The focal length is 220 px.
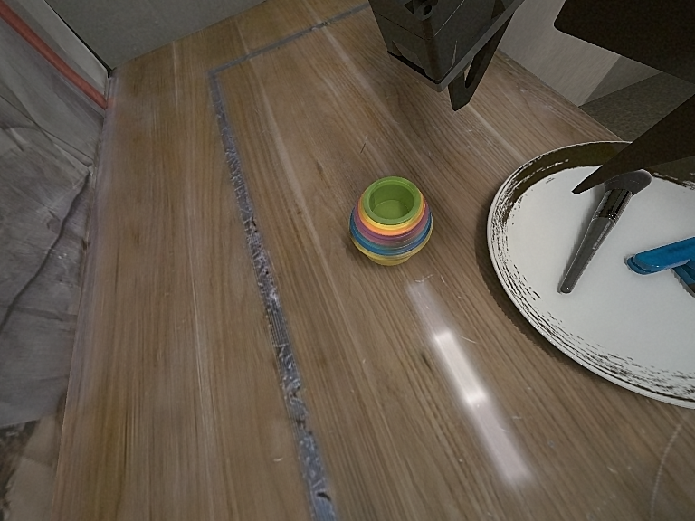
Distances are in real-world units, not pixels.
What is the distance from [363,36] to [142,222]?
0.54 metres

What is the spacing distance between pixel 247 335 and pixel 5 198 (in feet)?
1.18

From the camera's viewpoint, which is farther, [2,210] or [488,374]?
[2,210]

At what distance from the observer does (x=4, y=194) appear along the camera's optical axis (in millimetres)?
281

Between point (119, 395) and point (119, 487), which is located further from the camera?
point (119, 395)

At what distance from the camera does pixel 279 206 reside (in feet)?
1.04

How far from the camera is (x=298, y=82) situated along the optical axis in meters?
0.42

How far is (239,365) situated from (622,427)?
1.143 ft

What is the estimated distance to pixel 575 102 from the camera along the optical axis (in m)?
1.30

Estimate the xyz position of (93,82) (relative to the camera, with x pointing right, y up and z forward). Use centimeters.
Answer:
(-57.5, 40.3, 50.0)

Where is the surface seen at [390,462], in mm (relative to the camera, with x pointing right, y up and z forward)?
(38, -177, 193)

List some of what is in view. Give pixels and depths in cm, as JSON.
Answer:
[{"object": "green toy cup", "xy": [388, 208], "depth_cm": 22.3}, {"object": "blue toy cup", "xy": [374, 250], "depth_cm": 21.1}, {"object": "black makeup brush", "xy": [601, 224], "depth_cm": 21.6}, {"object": "orange toy cup", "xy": [402, 231], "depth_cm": 19.0}, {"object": "large yellow toy cup", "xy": [395, 261], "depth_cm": 24.0}]

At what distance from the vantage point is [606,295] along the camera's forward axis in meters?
0.21

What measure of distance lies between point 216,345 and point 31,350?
0.714ft

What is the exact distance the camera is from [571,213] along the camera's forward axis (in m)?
0.24

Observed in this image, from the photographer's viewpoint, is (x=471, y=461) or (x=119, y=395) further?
(x=119, y=395)

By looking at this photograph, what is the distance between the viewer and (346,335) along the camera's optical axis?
0.24 metres

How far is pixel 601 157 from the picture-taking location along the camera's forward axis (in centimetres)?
25.2
